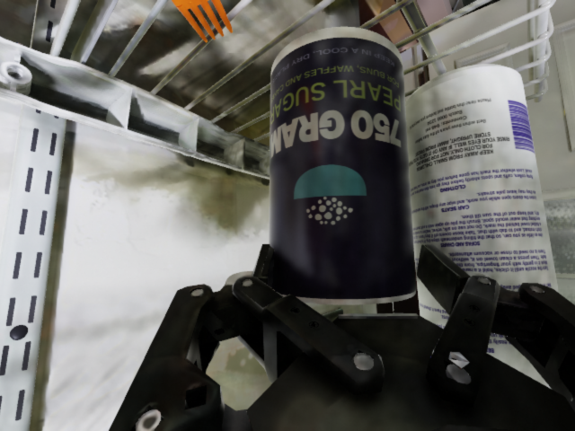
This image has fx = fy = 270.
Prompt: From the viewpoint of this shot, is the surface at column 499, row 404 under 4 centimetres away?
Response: nope

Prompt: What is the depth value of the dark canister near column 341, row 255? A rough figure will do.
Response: 12 centimetres

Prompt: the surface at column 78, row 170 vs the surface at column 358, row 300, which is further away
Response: the surface at column 78, row 170

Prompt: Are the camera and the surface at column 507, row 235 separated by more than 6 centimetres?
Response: yep

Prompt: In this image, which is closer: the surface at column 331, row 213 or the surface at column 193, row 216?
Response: the surface at column 331, row 213

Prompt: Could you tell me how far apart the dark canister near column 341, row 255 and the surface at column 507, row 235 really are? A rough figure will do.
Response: 10 centimetres

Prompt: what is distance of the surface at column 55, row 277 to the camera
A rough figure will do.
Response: 24 centimetres

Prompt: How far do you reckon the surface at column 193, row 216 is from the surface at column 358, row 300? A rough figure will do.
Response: 26 centimetres

